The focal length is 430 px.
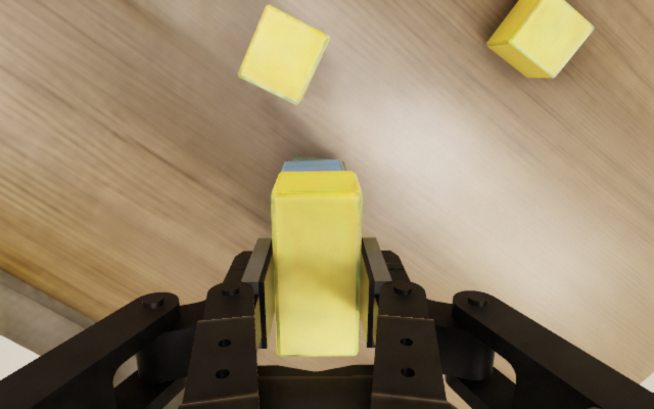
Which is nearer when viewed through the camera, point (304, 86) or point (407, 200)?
point (304, 86)

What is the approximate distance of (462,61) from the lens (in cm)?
23.1

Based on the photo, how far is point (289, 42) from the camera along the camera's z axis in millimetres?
172

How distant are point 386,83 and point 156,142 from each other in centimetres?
13.3

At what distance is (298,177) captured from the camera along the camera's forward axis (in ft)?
0.494

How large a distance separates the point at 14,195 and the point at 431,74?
0.249m

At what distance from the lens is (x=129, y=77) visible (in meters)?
0.230

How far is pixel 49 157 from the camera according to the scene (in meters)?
0.243

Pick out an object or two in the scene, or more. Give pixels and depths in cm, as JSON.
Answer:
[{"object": "yellow cube", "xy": [546, 30], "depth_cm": 20.1}, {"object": "yellow bar", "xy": [308, 240], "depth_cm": 13.7}]

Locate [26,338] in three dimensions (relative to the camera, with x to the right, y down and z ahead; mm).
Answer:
(-196, 87, 277)

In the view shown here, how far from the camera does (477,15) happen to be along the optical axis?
224mm

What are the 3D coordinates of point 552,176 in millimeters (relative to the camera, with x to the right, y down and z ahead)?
(133, -17, 252)

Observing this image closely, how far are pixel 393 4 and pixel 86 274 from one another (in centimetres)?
24.0

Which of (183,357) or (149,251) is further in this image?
(149,251)

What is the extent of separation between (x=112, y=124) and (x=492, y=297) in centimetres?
21.7

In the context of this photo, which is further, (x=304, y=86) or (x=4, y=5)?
(x=4, y=5)

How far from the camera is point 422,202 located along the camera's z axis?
10.04 inches

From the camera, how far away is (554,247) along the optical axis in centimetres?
26.6
